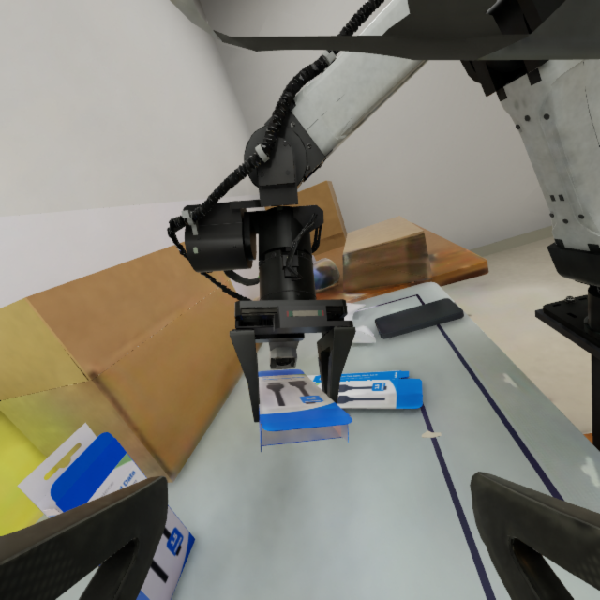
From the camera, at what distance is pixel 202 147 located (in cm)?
146.8

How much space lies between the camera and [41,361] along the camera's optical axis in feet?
1.189

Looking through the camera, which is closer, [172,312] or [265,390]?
[265,390]

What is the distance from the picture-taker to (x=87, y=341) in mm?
363

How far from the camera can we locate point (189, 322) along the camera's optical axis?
1.759 feet

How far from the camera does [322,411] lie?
202mm

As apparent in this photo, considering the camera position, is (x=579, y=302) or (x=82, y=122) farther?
(x=82, y=122)

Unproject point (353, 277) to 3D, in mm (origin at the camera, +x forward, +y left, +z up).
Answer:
(823, -165, 70)

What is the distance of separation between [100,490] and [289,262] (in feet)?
0.880

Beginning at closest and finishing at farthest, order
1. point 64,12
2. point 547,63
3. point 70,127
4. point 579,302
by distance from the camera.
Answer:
1. point 547,63
2. point 579,302
3. point 70,127
4. point 64,12

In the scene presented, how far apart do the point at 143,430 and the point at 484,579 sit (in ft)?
1.379

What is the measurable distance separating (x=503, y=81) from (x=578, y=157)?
0.104m

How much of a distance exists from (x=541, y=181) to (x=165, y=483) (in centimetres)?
41.4

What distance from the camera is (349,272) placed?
0.816m

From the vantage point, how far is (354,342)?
0.573m

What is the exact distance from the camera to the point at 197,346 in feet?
1.761

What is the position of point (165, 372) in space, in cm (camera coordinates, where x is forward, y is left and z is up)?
(45.6, 22.8, -12.3)
